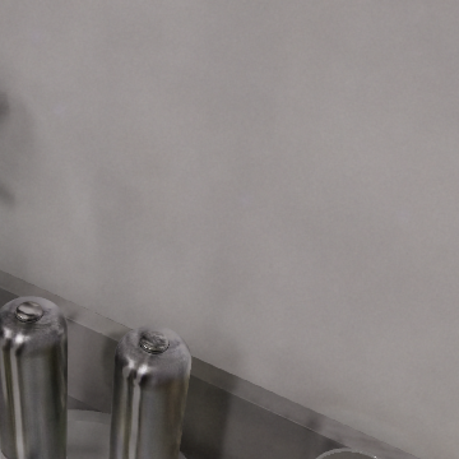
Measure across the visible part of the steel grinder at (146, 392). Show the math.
Real size ≈ 4.8 cm
Edge pixels: (112, 390), (187, 395)
Size in pixels = sqrt((187 - 112)^2 + (395 - 390)^2) = 75 px
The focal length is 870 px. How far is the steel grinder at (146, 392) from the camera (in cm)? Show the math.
Distance = focal length * real size / size in pixels = 870 * 4.8 / 75 = 55.7 cm
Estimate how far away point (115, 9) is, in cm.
56.6
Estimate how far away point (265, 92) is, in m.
0.542
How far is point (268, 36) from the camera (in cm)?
52.1
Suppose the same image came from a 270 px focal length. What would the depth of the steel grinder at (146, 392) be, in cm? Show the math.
Distance = focal length * real size / size in pixels = 270 * 4.8 / 75 = 17.3 cm
